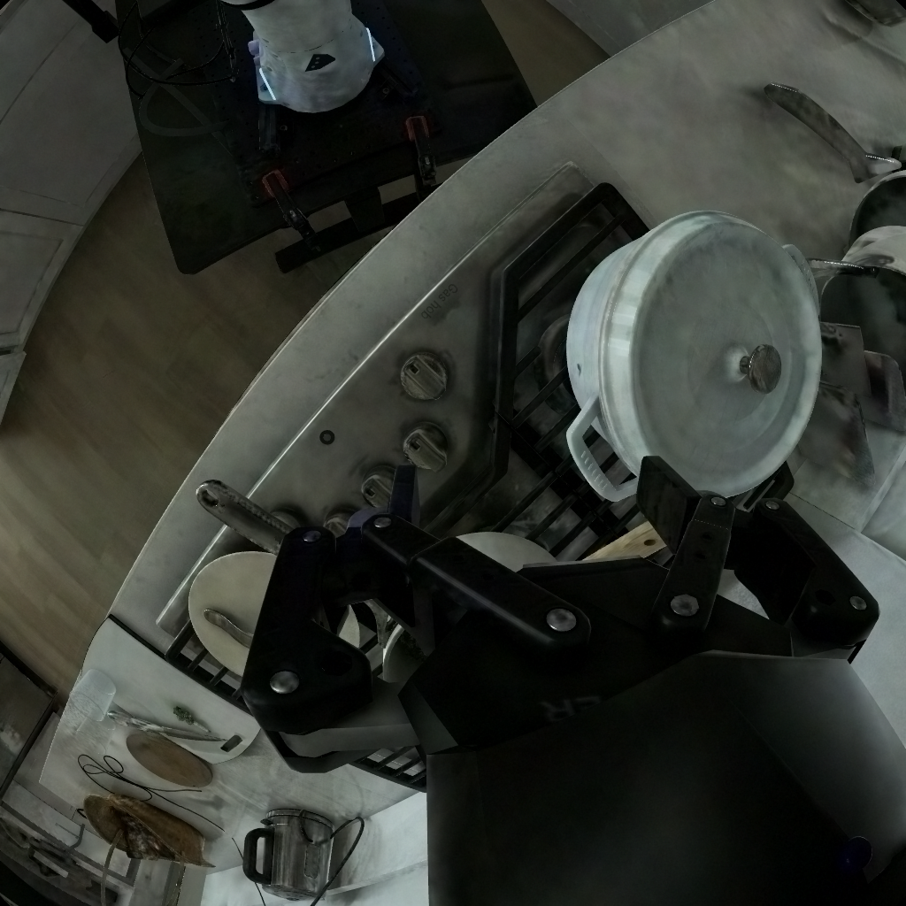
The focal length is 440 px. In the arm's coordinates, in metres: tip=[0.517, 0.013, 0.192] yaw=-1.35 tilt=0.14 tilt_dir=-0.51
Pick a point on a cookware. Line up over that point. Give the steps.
Cookware: at (682, 373)
Going straight down, the gripper lands at: (450, 378)
Error right in the image ≈ 0.154 m
Error up in the image ≈ 0.023 m
Image right, in the arm's axes = (cos(yaw), sin(yaw)) = (cos(-1.35), sin(-1.35)) = (0.219, -0.976)
Image up, in the arm's axes = (-sin(yaw), cos(yaw)) = (0.976, 0.219)
Move = error right * image right + error up * image up = 0.154 * (0.219, -0.976) + 0.023 * (0.976, 0.219) = (0.056, -0.145) m
Target = tip + move = (0.517, 0.013) + (0.056, -0.145) = (0.573, -0.132) m
Distance to move = sqrt(0.056^2 + (-0.145)^2) = 0.155 m
Lined up before moving (within 0.02 m)? 0.155 >= 0.02, so no
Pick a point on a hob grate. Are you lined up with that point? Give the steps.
Hob grate: at (509, 339)
Going straight down, the gripper lands at: (450, 378)
Error right in the image ≈ 0.050 m
Error up in the image ≈ 0.039 m
Image right, in the arm's axes = (cos(yaw), sin(yaw)) = (cos(-1.35), sin(-1.35)) = (0.219, -0.976)
Image up, in the arm's axes = (-sin(yaw), cos(yaw)) = (0.976, 0.219)
Move = error right * image right + error up * image up = 0.050 * (0.219, -0.976) + 0.039 * (0.976, 0.219) = (0.049, -0.040) m
Target = tip + move = (0.517, 0.013) + (0.049, -0.040) = (0.566, -0.027) m
Distance to move = sqrt(0.049^2 + (-0.040)^2) = 0.063 m
Lined up (within 0.02 m)? 0.063 >= 0.02, so no
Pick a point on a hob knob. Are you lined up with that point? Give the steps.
Hob knob: at (416, 446)
Going straight down, the gripper lands at: (450, 378)
Error right in the image ≈ -0.038 m
Error up in the image ≈ -0.054 m
Image right, in the arm's axes = (cos(yaw), sin(yaw)) = (cos(-1.35), sin(-1.35)) = (0.219, -0.976)
Image up, in the arm's axes = (-sin(yaw), cos(yaw)) = (0.976, 0.219)
Move = error right * image right + error up * image up = -0.038 * (0.219, -0.976) + (-0.054) * (0.976, 0.219) = (-0.061, 0.025) m
Target = tip + move = (0.517, 0.013) + (-0.061, 0.025) = (0.456, 0.038) m
Distance to move = sqrt((-0.061)^2 + 0.025^2) = 0.066 m
Lined up (within 0.02 m)? 0.066 >= 0.02, so no
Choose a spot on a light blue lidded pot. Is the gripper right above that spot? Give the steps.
Light blue lidded pot: at (587, 341)
Going straight down, the gripper lands at: (450, 378)
Error right in the image ≈ 0.092 m
Error up in the image ≈ 0.042 m
Image right, in the arm's axes = (cos(yaw), sin(yaw)) = (cos(-1.35), sin(-1.35)) = (0.219, -0.976)
Image up, in the arm's axes = (-sin(yaw), cos(yaw)) = (0.976, 0.219)
Move = error right * image right + error up * image up = 0.092 * (0.219, -0.976) + 0.042 * (0.976, 0.219) = (0.061, -0.081) m
Target = tip + move = (0.517, 0.013) + (0.061, -0.081) = (0.578, -0.068) m
Distance to move = sqrt(0.061^2 + (-0.081)^2) = 0.101 m
Lined up (within 0.02 m)? 0.101 >= 0.02, so no
